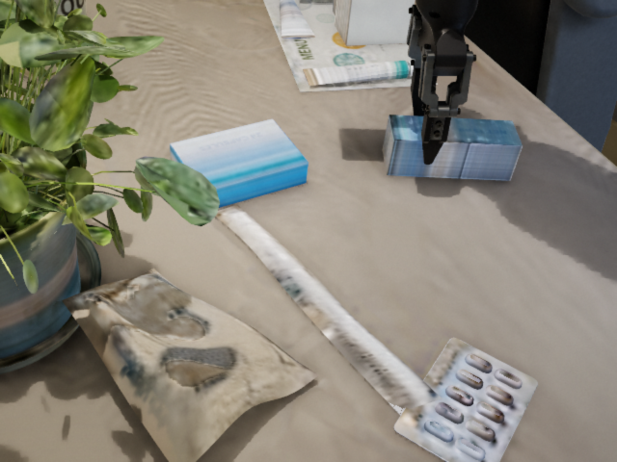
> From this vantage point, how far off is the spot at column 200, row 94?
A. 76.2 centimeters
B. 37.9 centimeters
A. 76.2 centimeters
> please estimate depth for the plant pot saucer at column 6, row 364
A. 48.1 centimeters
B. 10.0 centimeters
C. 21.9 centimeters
A. 48.1 centimeters
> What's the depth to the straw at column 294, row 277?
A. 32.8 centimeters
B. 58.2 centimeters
B. 58.2 centimeters
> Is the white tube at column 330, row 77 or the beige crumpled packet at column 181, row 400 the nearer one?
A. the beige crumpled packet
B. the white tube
A. the beige crumpled packet
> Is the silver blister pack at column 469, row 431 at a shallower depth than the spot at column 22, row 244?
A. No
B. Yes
A. No
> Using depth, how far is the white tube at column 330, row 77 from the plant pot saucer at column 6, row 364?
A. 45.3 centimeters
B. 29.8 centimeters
A. 45.3 centimeters
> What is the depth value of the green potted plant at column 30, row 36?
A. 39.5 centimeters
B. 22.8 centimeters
A. 39.5 centimeters
